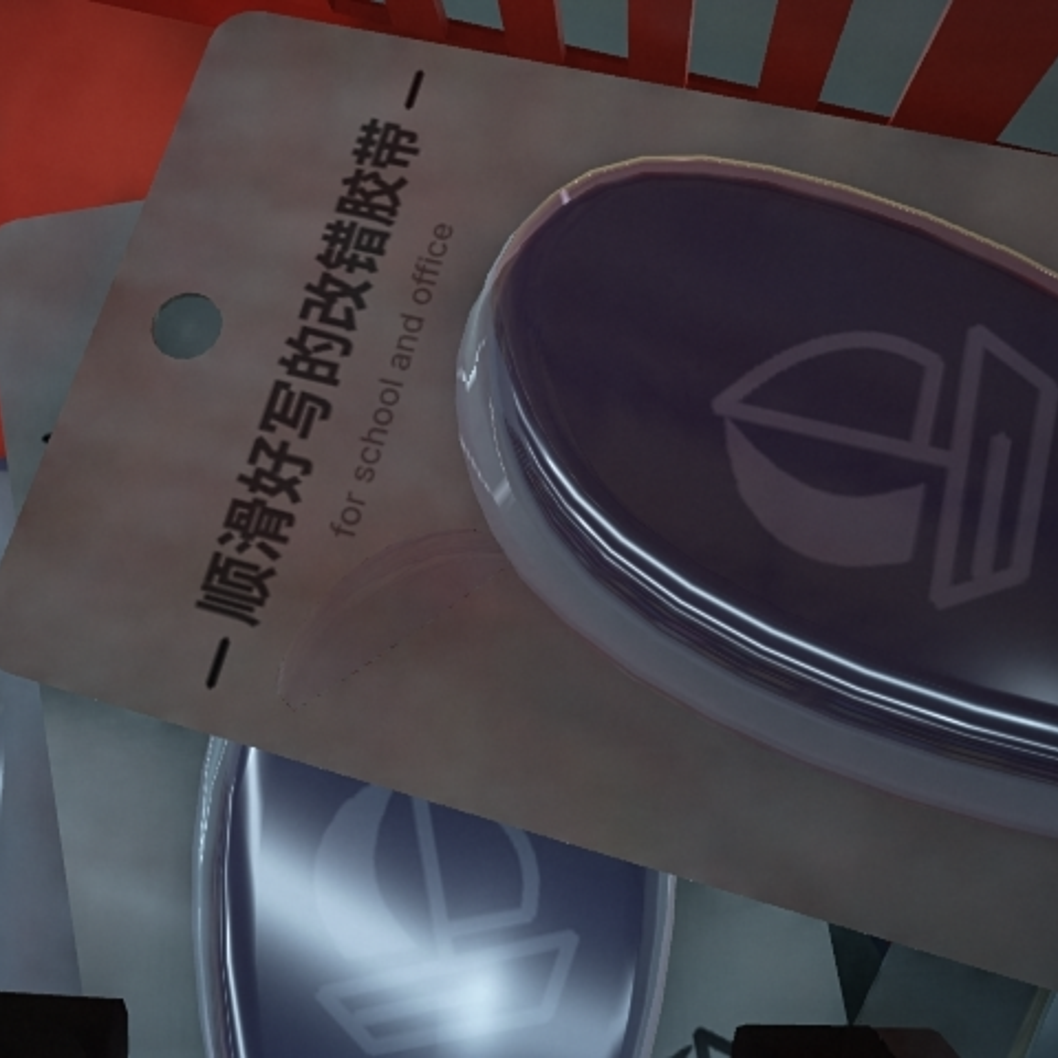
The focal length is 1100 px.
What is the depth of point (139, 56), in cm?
13.8
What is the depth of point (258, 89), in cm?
11.4
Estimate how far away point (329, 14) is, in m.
0.13
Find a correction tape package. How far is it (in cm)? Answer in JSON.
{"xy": [871, 541], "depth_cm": 8.1}
